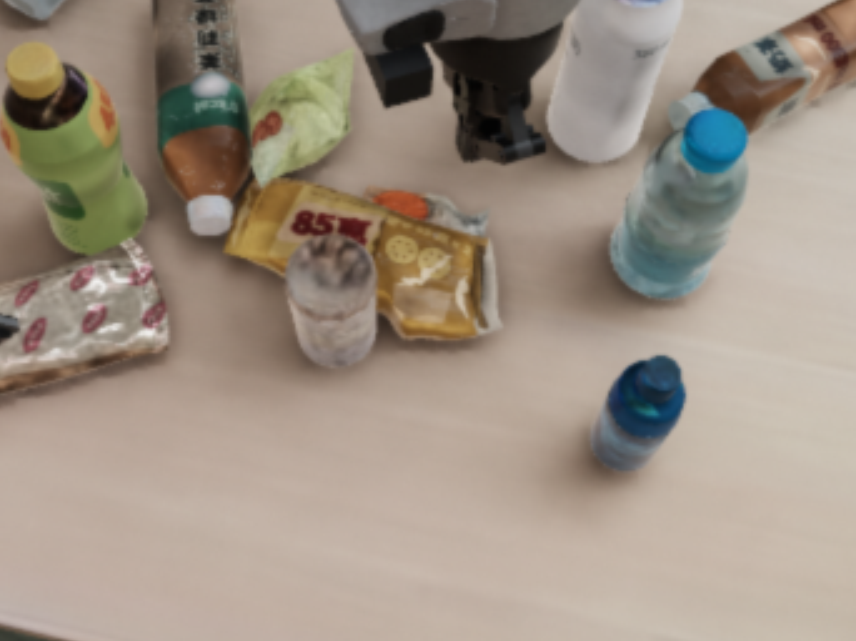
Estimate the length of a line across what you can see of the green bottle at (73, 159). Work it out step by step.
Actual span ≈ 5.9 cm
Edges: (27, 177), (119, 142)
Span in the image = √((119 - 27)² + (177 - 142)²) = 98 px
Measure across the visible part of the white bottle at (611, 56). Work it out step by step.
Actual span ≈ 6.3 cm
Edges: (566, 40), (658, 73)
Span in the image = √((658 - 566)² + (73 - 40)²) = 98 px
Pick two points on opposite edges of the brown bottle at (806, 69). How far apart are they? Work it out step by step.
Actual span ≈ 6.0 cm
Edges: (784, 27), (820, 97)
Span in the image = √((820 - 784)² + (97 - 27)²) = 79 px
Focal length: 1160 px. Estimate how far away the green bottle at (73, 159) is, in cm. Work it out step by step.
Depth = focal length × actual span / span in the image = 1160 × 5.9 / 98 = 69.8 cm
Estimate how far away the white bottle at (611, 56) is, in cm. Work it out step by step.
Depth = focal length × actual span / span in the image = 1160 × 6.3 / 98 = 74.6 cm
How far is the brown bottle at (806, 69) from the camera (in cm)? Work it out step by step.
Depth = focal length × actual span / span in the image = 1160 × 6.0 / 79 = 88.1 cm
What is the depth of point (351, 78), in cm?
84.9
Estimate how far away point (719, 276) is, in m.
0.794
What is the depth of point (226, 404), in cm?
75.5
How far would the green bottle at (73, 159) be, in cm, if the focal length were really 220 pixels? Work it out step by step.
Depth = focal length × actual span / span in the image = 220 × 5.9 / 98 = 13.2 cm
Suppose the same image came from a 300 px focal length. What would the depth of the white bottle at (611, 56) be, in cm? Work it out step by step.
Depth = focal length × actual span / span in the image = 300 × 6.3 / 98 = 19.3 cm
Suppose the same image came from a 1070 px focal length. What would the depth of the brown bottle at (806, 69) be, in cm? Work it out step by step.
Depth = focal length × actual span / span in the image = 1070 × 6.0 / 79 = 81.3 cm
